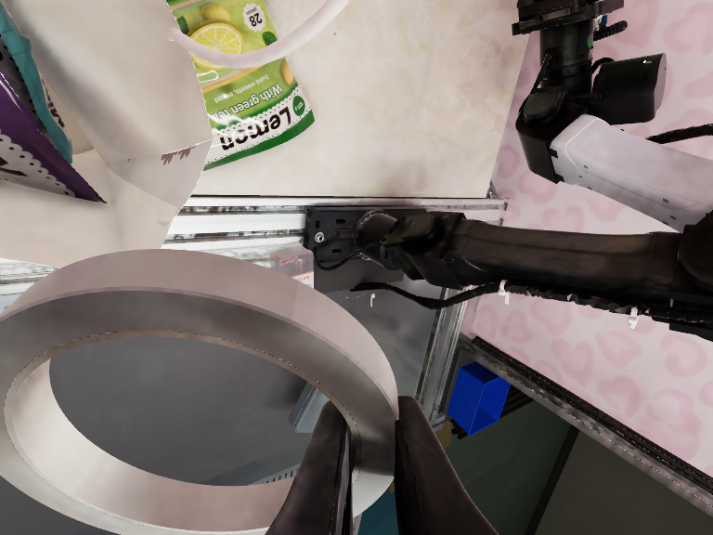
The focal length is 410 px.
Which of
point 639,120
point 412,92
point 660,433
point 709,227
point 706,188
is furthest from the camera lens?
point 660,433

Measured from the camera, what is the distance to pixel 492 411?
3.235ft

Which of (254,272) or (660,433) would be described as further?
(660,433)

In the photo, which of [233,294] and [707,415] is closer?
[233,294]

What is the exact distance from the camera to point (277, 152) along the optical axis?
18.10 inches

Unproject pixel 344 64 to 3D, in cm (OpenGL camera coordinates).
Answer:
(-1.3, 23.1, -46.8)

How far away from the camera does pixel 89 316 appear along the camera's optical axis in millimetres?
72

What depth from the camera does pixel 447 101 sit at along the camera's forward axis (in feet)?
1.904

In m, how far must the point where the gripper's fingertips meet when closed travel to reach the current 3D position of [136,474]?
0.074

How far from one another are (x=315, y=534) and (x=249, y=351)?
0.105 feet

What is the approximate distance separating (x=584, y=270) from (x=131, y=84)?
36.0 cm

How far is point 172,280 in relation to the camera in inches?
2.80

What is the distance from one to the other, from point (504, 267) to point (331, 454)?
1.188 feet

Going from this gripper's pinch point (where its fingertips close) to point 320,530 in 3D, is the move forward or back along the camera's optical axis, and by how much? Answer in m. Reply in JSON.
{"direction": "back", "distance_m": 0.040}

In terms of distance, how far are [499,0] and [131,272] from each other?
659mm

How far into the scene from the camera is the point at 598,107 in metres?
0.468

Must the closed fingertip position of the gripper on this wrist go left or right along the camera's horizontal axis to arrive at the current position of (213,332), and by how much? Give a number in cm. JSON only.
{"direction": "left", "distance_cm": 3.0}

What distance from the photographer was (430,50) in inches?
20.86

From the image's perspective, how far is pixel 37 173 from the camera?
0.721 feet

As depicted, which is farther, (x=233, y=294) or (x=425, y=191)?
(x=425, y=191)

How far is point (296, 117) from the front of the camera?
1.399 feet

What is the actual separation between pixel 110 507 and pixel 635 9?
77.7 centimetres

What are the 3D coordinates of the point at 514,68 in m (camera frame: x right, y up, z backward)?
(0.244, 0.307, -0.635)

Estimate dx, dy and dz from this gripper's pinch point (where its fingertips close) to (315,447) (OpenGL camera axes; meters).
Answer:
(-0.012, 0.002, 0.020)

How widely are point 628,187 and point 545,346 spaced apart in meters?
0.402

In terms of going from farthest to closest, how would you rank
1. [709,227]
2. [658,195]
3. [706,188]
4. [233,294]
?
[658,195], [706,188], [709,227], [233,294]

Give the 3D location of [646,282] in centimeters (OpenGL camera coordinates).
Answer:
(22.9, -1.2, -32.5)
